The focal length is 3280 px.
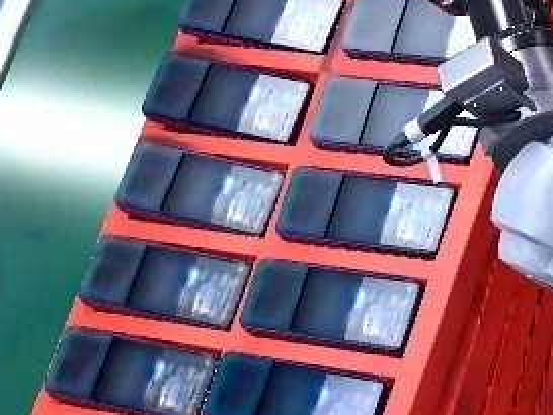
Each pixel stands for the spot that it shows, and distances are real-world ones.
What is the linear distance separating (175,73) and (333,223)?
195 millimetres

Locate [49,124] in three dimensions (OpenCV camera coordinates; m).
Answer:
(-0.191, -0.070, 2.763)

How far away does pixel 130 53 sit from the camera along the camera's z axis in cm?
273.7

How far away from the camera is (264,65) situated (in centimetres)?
231.6

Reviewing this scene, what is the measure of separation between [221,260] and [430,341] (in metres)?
0.19

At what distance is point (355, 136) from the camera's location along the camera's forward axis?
2.24 metres

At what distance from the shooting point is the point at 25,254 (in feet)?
8.88

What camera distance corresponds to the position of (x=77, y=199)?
2.70 meters

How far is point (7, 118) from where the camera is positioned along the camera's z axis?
9.194 ft

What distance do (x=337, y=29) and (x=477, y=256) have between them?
21.6 cm

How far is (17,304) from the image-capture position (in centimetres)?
268.5

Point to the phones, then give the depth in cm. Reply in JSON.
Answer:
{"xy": [294, 393], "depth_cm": 217.6}

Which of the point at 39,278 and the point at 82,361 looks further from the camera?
the point at 39,278

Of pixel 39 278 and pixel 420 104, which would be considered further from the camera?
pixel 39 278

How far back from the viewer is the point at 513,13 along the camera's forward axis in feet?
6.83

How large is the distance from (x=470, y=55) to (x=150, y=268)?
0.37m

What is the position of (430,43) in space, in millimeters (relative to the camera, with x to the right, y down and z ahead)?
(106, -113, 2250)

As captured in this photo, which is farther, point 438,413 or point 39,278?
point 39,278
